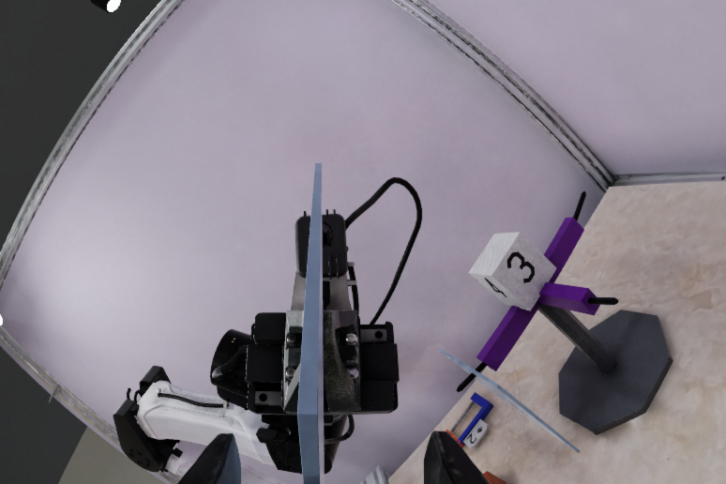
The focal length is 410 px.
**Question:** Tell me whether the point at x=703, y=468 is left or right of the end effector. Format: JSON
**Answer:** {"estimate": "right"}

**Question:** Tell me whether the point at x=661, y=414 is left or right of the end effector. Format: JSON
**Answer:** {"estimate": "right"}

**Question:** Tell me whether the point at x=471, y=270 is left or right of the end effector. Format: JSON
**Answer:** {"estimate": "right"}

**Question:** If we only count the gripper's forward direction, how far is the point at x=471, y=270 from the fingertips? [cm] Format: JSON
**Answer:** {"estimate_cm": 29.5}

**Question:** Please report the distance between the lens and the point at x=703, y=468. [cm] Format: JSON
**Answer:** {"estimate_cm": 22.9}

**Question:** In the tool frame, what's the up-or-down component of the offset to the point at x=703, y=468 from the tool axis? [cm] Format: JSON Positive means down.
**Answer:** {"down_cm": 17.8}

